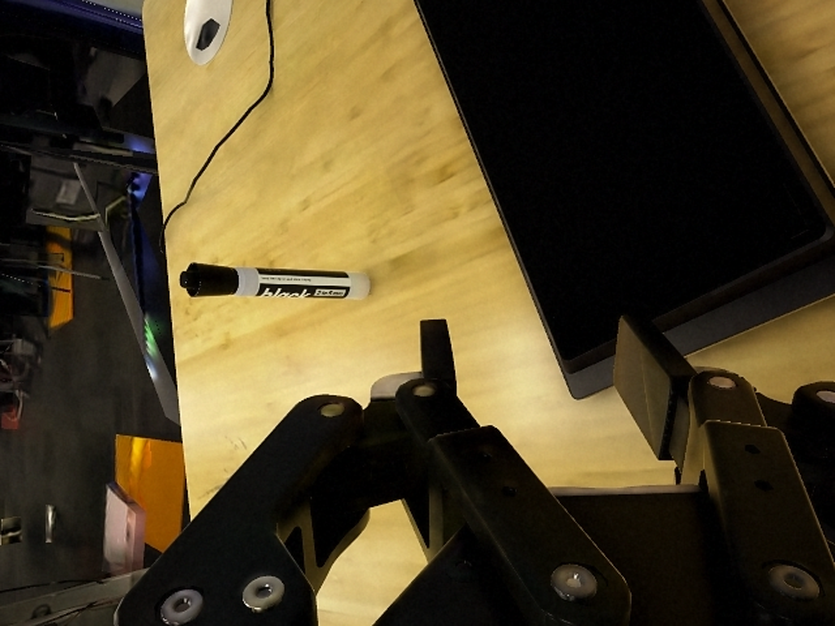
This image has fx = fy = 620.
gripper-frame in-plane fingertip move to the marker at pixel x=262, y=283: Left: 11.8 cm and down: 4.2 cm
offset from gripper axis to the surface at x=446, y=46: Left: 1.6 cm and up: 8.1 cm
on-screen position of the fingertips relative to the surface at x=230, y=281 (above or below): Below
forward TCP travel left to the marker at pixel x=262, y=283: 17.1 cm
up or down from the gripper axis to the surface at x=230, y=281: Down
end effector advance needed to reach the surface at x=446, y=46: 20.3 cm
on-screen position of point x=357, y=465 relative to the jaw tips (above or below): Below
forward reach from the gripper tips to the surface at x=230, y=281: 15.8 cm
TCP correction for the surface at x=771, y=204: Right: 9.0 cm and up: 2.9 cm
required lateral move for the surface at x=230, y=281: Left
